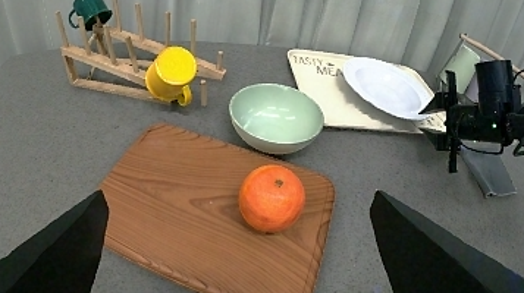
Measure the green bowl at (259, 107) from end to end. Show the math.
True size ≈ 14.4 cm
Edges: (231, 118), (324, 118)
Size in pixels = 324 − 231 = 93 px
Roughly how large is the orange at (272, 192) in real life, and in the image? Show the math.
True size ≈ 7.1 cm
Edges: (272, 165), (272, 231)
Size in pixels = 231 − 165 = 66 px
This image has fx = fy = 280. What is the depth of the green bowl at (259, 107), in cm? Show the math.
Depth = focal length × true size ÷ size in pixels = 280 × 14.4 ÷ 93 = 43.4 cm
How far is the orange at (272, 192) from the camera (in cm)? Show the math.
Depth = focal length × true size ÷ size in pixels = 280 × 7.1 ÷ 66 = 30.1 cm
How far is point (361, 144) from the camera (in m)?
0.456
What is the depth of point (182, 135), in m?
0.424
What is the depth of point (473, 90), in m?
0.531
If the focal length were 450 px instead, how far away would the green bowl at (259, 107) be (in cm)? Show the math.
Depth = focal length × true size ÷ size in pixels = 450 × 14.4 ÷ 93 = 69.7 cm
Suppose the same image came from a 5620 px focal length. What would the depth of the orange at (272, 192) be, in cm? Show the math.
Depth = focal length × true size ÷ size in pixels = 5620 × 7.1 ÷ 66 = 604.6 cm
